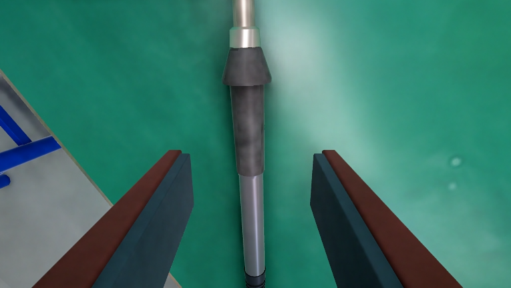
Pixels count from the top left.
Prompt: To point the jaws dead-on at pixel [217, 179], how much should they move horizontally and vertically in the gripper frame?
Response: Move the gripper 1.8 cm left and 2.2 cm down.

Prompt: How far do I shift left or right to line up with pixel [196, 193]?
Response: I'd say 2.9 cm left.

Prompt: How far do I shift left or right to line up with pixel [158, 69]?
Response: I'd say 4.2 cm left.

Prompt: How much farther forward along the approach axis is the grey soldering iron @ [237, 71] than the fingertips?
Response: 2.8 cm in the pointing direction.

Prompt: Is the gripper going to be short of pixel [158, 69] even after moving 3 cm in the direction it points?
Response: Yes

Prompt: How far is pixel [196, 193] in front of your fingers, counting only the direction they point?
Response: Roughly 4.5 cm.

